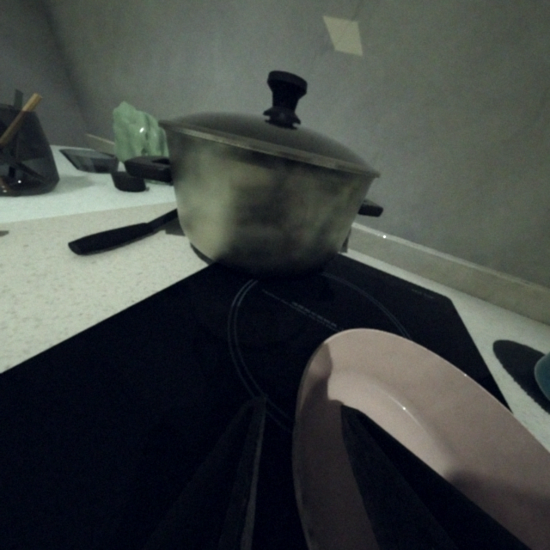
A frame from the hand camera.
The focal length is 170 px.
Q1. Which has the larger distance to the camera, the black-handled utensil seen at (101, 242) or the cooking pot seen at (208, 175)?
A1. the black-handled utensil

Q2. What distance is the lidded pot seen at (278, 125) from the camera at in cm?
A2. 13.2 cm

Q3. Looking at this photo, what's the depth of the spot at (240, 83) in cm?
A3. 32.3 cm

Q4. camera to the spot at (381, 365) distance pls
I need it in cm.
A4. 12.1 cm

